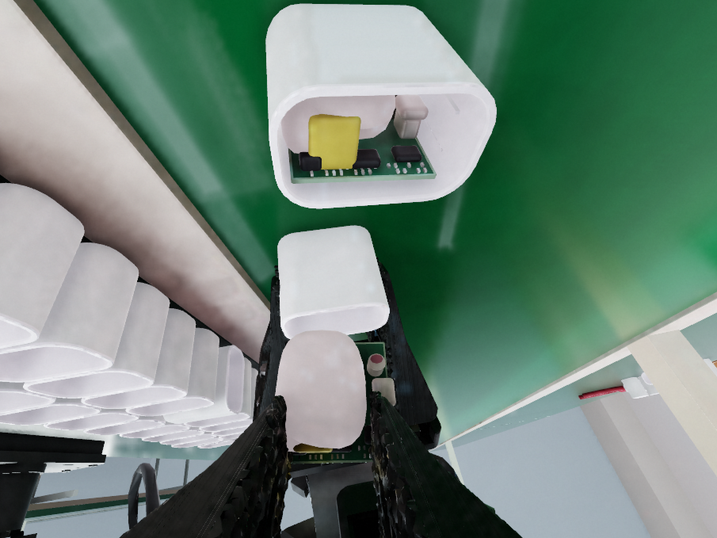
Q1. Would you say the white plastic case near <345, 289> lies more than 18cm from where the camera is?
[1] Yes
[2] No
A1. [2] No

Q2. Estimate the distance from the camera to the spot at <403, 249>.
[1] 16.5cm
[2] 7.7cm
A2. [1] 16.5cm

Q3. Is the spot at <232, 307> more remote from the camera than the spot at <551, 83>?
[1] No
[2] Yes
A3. [2] Yes

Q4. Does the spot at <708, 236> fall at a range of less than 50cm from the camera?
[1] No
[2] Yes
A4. [2] Yes

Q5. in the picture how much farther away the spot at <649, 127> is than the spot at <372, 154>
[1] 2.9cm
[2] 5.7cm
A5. [2] 5.7cm

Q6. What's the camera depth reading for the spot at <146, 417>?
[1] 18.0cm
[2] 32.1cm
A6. [1] 18.0cm

